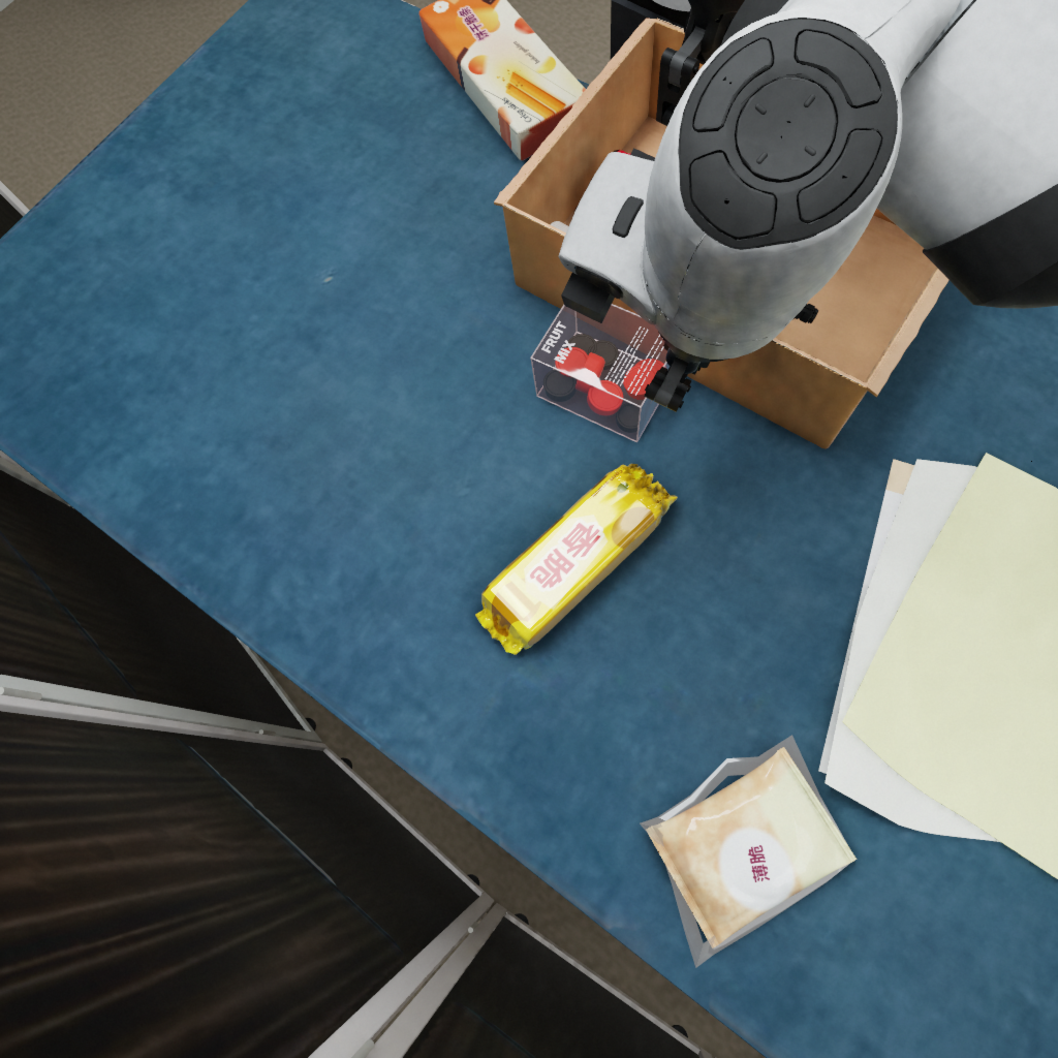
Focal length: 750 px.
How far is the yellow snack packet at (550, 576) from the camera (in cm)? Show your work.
Real size ≈ 19.9 cm
Endpoints: (490, 634), (652, 479)
Apparent size = √((652 - 490)² + (634 - 479)²) = 224 px
Distance from the camera = focal length × real size / apparent size = 750 × 19.9 / 224 = 66.6 cm
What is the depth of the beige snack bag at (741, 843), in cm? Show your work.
Real size ≈ 13.6 cm
Endpoints: (672, 888), (819, 793)
Apparent size = √((819 - 672)² + (888 - 793)²) = 175 px
Distance from the camera = focal length × real size / apparent size = 750 × 13.6 / 175 = 58.3 cm
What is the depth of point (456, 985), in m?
0.786
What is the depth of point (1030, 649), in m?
0.614
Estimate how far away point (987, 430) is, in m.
0.682
